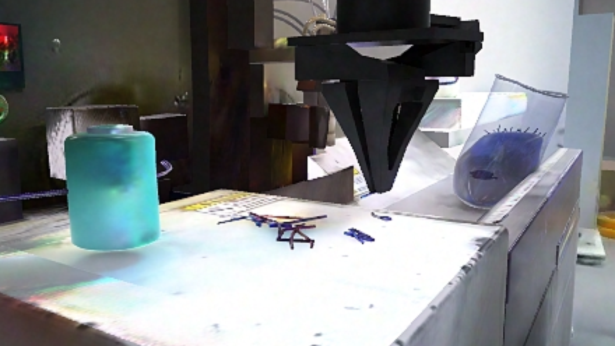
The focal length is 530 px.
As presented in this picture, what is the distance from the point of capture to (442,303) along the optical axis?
24.4cm

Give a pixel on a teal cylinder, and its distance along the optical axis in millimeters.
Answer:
[125,212], 299 millimeters

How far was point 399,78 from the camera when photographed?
314mm

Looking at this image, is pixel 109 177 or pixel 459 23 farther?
pixel 459 23

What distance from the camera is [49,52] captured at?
1.348ft

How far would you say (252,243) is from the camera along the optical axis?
1.062 feet

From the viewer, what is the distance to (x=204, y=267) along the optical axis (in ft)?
0.918

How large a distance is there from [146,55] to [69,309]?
0.328 metres

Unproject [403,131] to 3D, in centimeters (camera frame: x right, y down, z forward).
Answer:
(6.2, -2.7, 35.4)

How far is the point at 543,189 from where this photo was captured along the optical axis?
24.22 inches

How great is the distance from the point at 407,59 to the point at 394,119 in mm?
41

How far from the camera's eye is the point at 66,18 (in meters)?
0.421

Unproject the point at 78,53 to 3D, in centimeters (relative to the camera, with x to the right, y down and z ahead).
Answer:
(-19.1, -10.0, 43.4)

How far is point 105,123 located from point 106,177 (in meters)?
0.134

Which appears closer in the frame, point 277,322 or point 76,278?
point 277,322

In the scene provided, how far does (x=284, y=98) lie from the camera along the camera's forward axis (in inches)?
28.31

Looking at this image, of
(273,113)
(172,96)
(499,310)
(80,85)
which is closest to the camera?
(499,310)

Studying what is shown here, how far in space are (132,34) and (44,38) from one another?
91 mm
